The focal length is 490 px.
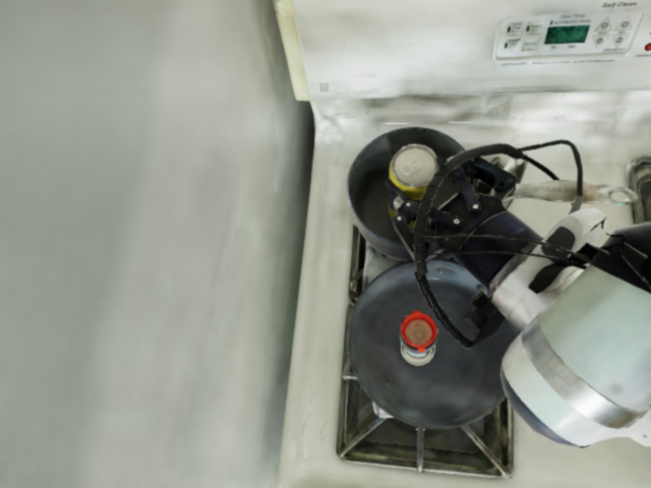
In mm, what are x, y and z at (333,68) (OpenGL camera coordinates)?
(10, 226, -633)

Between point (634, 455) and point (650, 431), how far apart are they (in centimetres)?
27.3

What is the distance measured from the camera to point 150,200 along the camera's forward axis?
0.373 metres

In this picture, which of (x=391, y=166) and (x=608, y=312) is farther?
(x=391, y=166)

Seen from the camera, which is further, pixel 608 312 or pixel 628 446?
pixel 628 446

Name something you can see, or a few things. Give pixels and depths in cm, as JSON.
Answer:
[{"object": "grate", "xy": [414, 467], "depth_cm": 62.4}, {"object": "pepper grinder", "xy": [423, 337], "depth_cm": 54.2}]

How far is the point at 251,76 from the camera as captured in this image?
586 mm

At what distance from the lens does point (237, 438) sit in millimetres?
575

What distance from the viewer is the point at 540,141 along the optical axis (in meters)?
0.742

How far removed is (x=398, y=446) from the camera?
658 millimetres

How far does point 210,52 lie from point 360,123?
35.8cm

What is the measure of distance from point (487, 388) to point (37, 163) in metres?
0.526

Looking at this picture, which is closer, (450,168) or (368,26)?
(450,168)

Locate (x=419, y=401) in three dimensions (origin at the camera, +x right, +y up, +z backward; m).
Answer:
(0.116, -0.194, -0.606)

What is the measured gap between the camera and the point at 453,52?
23.35 inches

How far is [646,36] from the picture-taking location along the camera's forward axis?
1.794 feet

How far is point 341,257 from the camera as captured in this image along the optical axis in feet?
2.429

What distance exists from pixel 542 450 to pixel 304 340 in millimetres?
334
